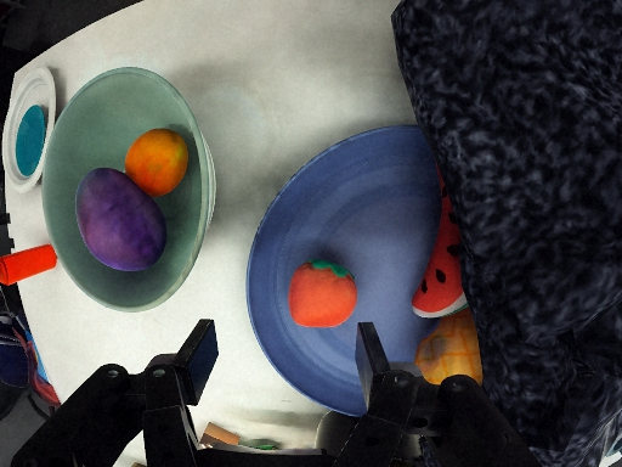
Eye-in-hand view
Say the depth of point column 445, row 212. In centimetres, please. Answer in JSON.
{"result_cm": 18.0}
Say the depth of point column 332, row 395. In centimetres, please. Answer in JSON.
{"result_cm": 23.1}
Say the depth of the red toy strawberry at column 328, row 287. In centimetres, please. Answer in JSON.
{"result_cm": 18.2}
